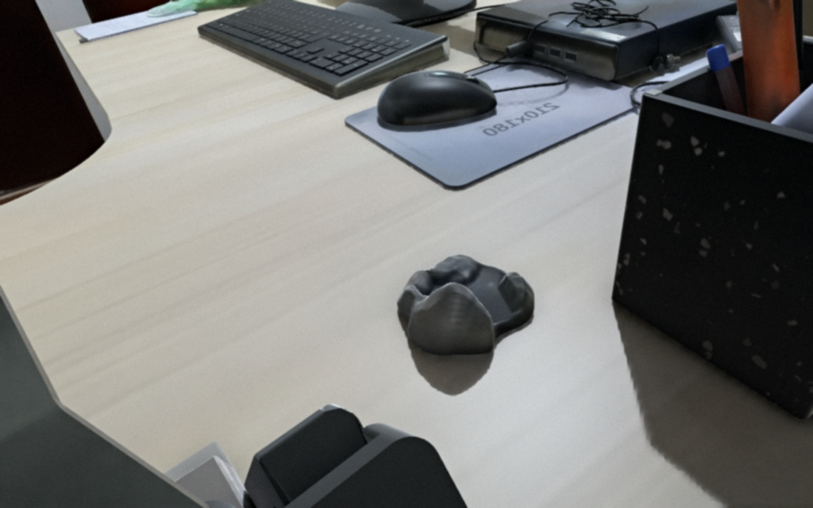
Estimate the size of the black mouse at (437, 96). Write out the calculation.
True span ≈ 9.9 cm
Opposite edges: (377, 103), (492, 90)
Span in pixels = √((492 − 377)² + (103 − 90)²) = 116 px
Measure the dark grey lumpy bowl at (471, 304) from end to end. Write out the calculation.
True span ≈ 6.4 cm
Opposite edges: (408, 332), (524, 278)
Span in pixels = √((524 − 408)² + (332 − 278)²) = 128 px
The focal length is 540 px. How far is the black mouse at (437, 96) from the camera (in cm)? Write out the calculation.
Depth = focal length × true span / span in pixels = 540 × 9.9 / 116 = 46.1 cm
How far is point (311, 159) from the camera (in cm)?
43.2
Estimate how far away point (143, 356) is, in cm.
27.1
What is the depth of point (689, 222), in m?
0.20
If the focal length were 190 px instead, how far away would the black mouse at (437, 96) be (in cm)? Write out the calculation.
Depth = focal length × true span / span in pixels = 190 × 9.9 / 116 = 16.2 cm
